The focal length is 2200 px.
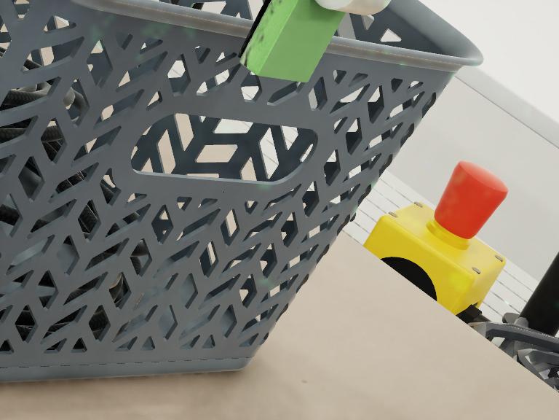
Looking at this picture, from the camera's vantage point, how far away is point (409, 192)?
1.583 metres

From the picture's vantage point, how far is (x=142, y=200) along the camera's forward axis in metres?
0.623

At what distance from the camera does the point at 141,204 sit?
624mm

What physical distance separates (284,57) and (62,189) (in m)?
0.202

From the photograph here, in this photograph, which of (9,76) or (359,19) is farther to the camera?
(359,19)

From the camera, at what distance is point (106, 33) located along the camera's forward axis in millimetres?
560

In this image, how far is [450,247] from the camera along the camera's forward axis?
1.352 metres

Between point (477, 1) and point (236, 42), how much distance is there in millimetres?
1480

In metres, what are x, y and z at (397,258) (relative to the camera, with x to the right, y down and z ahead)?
(0.072, 0.030, 1.339)

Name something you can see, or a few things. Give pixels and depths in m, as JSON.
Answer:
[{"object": "gray plastic basket", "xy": [204, 326], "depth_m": 0.696}]

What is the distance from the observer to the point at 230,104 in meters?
0.621

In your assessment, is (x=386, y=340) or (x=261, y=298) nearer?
(x=261, y=298)

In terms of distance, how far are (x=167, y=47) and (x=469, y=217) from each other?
0.780m

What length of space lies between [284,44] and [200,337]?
17.1 centimetres

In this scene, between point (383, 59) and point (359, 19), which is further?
point (359, 19)

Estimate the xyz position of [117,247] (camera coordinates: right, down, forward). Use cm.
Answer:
(-4.9, 1.1, 66.1)

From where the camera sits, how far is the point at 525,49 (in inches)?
77.60

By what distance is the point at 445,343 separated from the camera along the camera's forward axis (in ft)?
2.853
